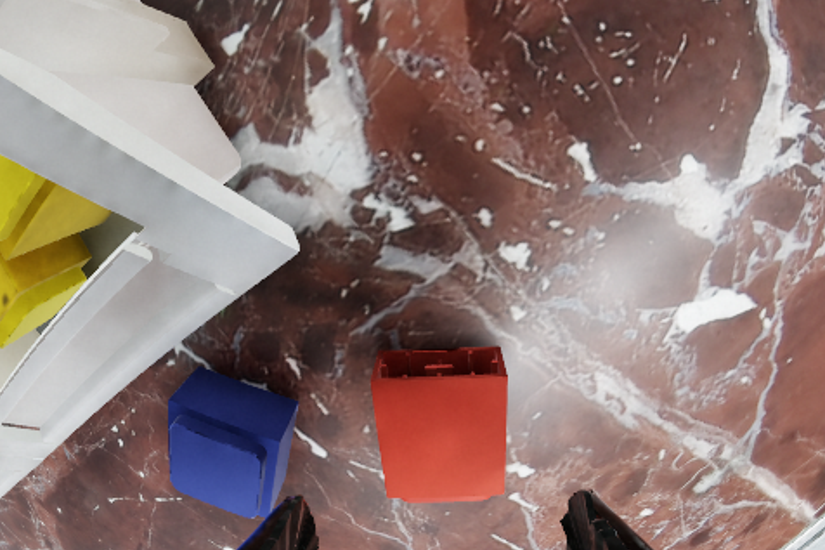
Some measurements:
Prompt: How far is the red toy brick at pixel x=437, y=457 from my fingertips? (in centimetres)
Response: About 2.3 cm

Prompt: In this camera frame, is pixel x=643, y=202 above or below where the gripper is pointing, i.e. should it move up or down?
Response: Up

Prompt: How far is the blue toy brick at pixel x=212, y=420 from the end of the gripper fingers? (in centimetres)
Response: About 6.1 cm

